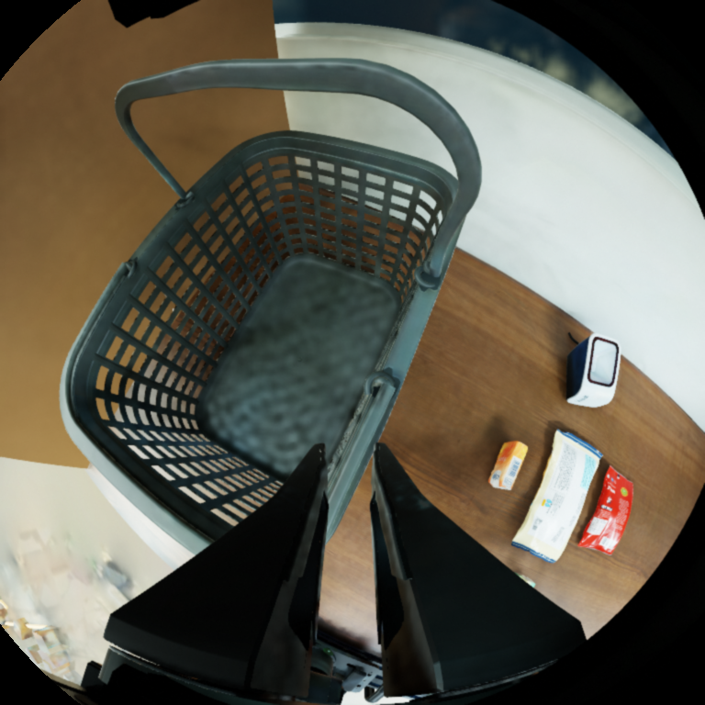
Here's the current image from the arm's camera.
How far is the white barcode scanner at 587,381 from me, looking through this camera? Answer in metres. Tell me briefly.
It's roughly 0.416 metres from the lens.
What distance is the orange tissue pack at 507,467 from the camera at? Answer in metres. Tell me briefly.
Somewhere near 0.389 metres.
Tell me the distance from the viewpoint to the red snack bag at 609,499. Answer in metres. Tell me briefly.
0.373 metres or so.
Could you work out the distance between the red snack bag at 609,499 and the point at 108,332? Answer in metres. Tell me briefly.
Somewhere around 0.789 metres.
